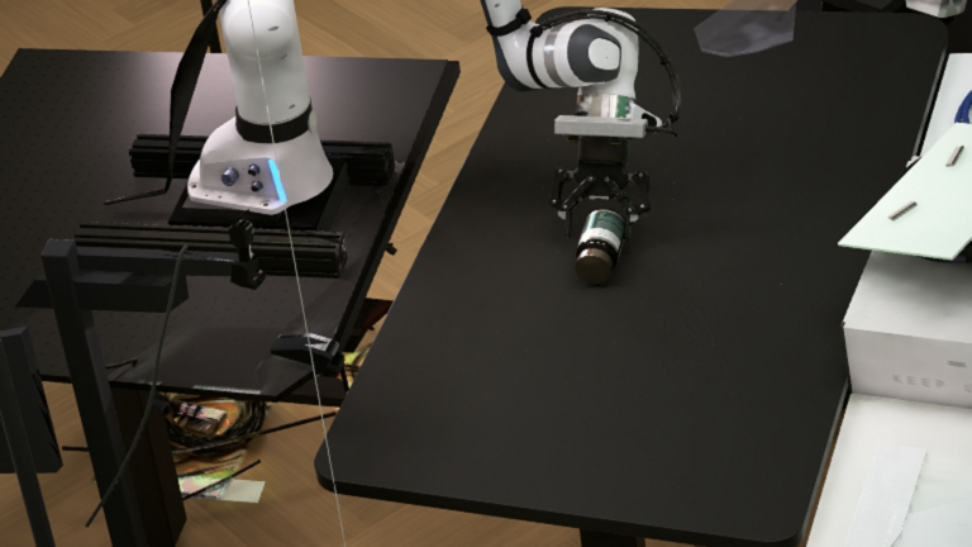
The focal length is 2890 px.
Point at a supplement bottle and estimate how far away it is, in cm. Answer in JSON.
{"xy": [611, 226], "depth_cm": 432.7}
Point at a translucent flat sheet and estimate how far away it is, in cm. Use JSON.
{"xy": [741, 37], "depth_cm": 478.2}
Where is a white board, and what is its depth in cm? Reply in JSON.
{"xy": [929, 205], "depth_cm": 409.3}
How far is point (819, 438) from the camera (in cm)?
398.0
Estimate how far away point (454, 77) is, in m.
4.796
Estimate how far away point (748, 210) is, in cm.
442.1
